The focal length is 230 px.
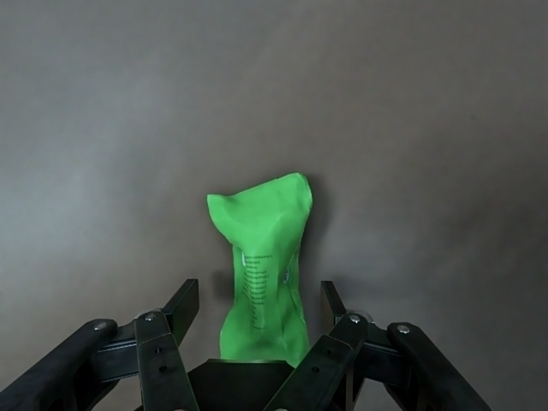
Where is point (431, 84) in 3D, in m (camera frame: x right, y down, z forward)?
(0.096, -0.074, 0.140)

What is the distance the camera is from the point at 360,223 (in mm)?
154

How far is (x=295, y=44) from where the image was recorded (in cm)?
13.8

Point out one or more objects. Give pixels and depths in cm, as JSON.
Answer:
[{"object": "green snack bag", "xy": [276, 330], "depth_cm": 12.3}]

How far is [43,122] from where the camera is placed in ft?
0.48

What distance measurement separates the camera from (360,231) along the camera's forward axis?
155mm

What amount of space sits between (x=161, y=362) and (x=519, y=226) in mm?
218

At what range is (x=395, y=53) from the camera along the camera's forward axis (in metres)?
0.14

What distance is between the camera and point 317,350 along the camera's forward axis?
79 mm

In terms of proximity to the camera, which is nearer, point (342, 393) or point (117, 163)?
point (342, 393)

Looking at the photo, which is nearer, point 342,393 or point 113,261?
point 342,393

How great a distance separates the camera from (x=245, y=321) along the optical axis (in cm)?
13.1

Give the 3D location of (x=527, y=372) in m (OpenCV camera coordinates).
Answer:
(0.189, 0.124, 0.170)

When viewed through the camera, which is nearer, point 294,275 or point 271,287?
point 271,287

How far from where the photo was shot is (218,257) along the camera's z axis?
0.16 meters

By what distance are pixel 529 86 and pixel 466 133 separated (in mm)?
44

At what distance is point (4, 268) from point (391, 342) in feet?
0.82

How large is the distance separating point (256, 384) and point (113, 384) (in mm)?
68
